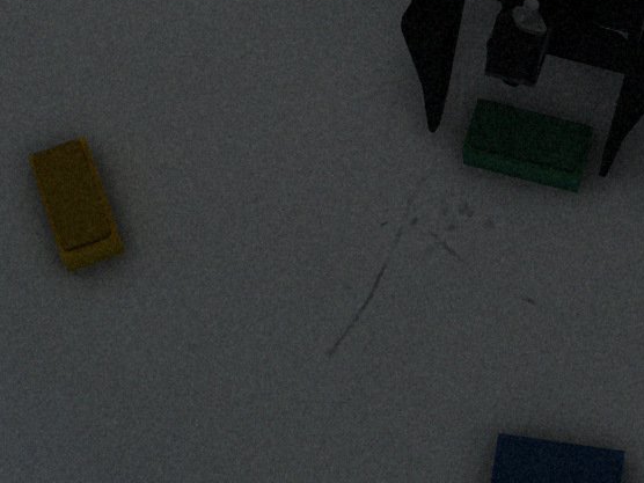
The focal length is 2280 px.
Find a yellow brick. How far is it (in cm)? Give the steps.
Pixel: (67, 174)
Opposite edges: (56, 146), (95, 262)
Size in pixels = √((95 - 56)² + (262 - 146)²) = 122 px
Physical size ≈ 6.6 cm
Distance from the camera = focal length · physical size / size in pixels = 2280 · 6.6 / 122 = 123.3 cm
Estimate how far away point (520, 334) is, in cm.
118.3
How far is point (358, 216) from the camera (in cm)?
121.3
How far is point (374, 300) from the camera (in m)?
1.19
